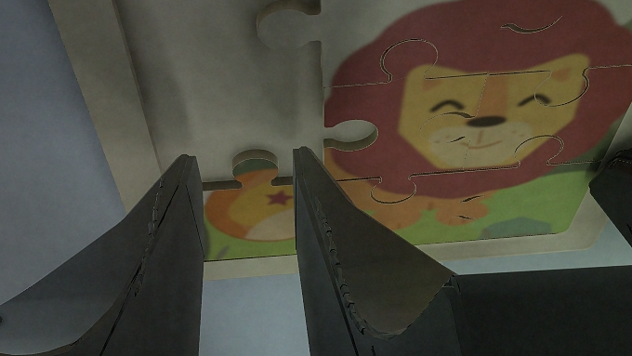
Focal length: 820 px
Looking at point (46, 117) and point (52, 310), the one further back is point (46, 117).
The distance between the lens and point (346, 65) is 14.1 centimetres.
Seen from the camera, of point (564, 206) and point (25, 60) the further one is point (564, 206).
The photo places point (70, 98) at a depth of 14.9 centimetres.
